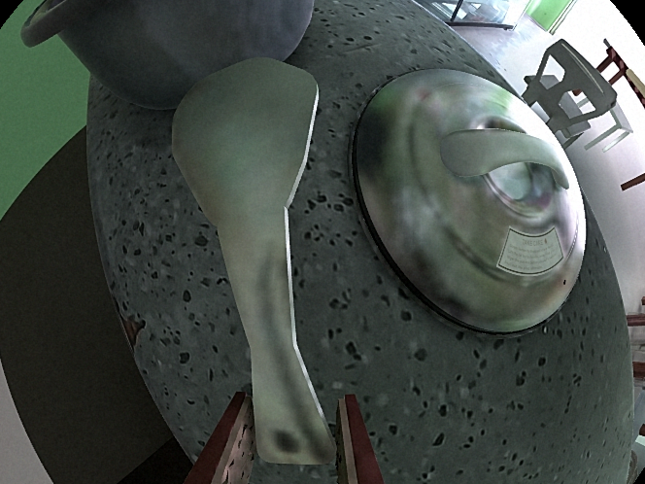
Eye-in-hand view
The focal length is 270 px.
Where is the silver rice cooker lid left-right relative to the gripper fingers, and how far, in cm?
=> 10.6 right
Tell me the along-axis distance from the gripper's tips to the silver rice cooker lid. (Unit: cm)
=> 10.3
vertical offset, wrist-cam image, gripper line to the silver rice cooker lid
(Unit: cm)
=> 9.5 up
